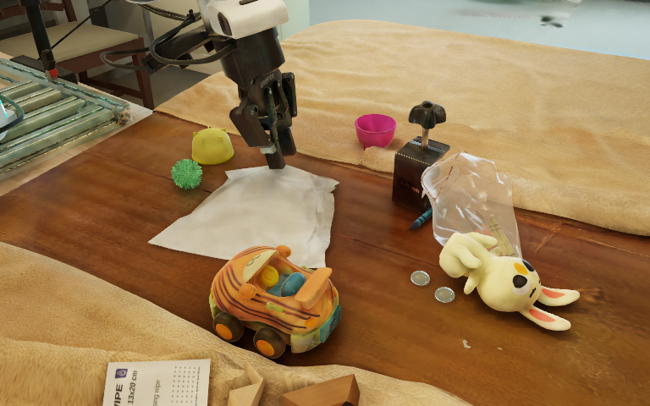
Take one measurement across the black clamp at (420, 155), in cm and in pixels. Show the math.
Physical span ≈ 13.1 cm
Edge pixels: (405, 206), (437, 104)
Span in the image = √((437 − 405)² + (206 − 104)²) = 107 px
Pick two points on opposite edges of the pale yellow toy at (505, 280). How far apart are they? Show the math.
Physical span ≈ 11.9 cm
Edge pixels: (444, 247), (554, 306)
Span in the image = √((554 − 444)² + (306 − 247)²) = 125 px
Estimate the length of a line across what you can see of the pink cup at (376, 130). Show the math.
Physical span ≈ 5.4 cm
Edge pixels: (356, 133), (395, 128)
Span in the image = √((395 − 356)² + (133 − 128)²) = 39 px
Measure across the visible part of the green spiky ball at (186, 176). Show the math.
Physical span ≈ 3.9 cm
Edge pixels: (186, 159), (186, 189)
Span in the image = 189 − 159 = 30 px
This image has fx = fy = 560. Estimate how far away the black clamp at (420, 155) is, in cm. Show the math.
Distance from the camera = focal length × physical span ÷ span in the image = 560 × 13.1 ÷ 107 = 68.6 cm
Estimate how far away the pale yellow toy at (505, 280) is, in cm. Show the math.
Distance from the camera = focal length × physical span ÷ span in the image = 560 × 11.9 ÷ 125 = 53.3 cm
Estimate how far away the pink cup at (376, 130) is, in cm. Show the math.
Distance from the camera = focal length × physical span ÷ span in the image = 560 × 5.4 ÷ 39 = 77.5 cm
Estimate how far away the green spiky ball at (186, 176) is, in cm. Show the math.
Distance from the camera = focal length × physical span ÷ span in the image = 560 × 3.9 ÷ 30 = 72.8 cm
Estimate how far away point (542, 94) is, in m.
0.96
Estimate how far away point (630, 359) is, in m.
0.49
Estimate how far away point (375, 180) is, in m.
0.74
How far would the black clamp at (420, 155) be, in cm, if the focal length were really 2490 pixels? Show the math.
Distance from the camera = focal length × physical span ÷ span in the image = 2490 × 13.1 ÷ 107 = 304.9 cm
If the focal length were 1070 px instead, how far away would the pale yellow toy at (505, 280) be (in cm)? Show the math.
Distance from the camera = focal length × physical span ÷ span in the image = 1070 × 11.9 ÷ 125 = 101.9 cm
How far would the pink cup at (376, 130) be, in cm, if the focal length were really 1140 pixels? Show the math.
Distance from the camera = focal length × physical span ÷ span in the image = 1140 × 5.4 ÷ 39 = 157.8 cm
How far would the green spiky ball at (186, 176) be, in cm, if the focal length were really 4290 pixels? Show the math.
Distance from the camera = focal length × physical span ÷ span in the image = 4290 × 3.9 ÷ 30 = 557.7 cm
